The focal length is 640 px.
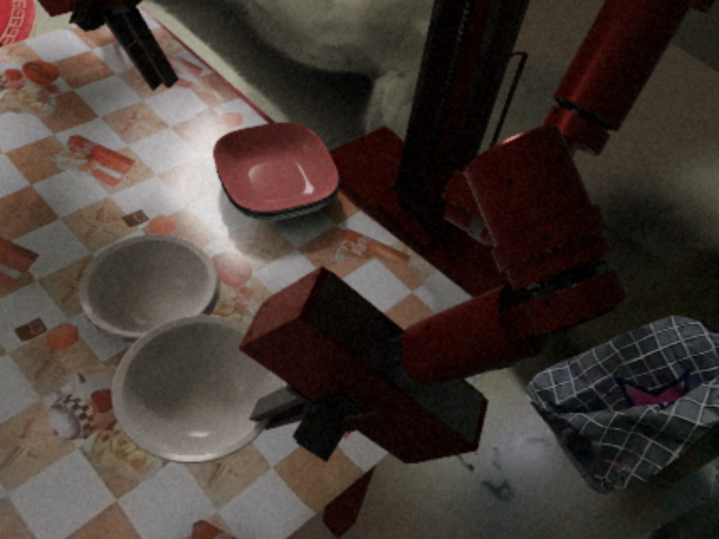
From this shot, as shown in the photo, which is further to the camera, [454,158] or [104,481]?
[454,158]

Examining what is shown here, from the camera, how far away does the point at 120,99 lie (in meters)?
0.932

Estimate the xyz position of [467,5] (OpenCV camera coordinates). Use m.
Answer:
(0.181, -0.434, 1.067)

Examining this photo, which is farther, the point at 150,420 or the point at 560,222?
the point at 150,420

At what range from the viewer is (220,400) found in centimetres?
58.3

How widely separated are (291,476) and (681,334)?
0.874 metres

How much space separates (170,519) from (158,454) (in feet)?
0.395

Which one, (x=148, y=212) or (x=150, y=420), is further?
(x=148, y=212)

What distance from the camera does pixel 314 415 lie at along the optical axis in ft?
1.431

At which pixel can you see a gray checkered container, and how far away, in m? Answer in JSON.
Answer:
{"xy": [659, 383], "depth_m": 1.138}

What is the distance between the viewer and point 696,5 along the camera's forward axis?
2.072ft

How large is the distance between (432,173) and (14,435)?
98.2 cm

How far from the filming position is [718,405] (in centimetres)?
104.9

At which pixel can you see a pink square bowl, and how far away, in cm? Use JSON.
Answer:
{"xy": [286, 150], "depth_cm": 88.0}

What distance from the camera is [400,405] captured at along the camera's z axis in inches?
16.41

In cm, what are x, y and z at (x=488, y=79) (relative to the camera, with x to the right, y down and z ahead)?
(22.9, -33.4, 113.2)

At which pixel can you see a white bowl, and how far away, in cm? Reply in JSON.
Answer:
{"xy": [131, 306], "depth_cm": 71.2}

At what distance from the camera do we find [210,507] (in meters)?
0.600

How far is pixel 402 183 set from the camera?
4.752ft

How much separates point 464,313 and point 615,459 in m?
0.904
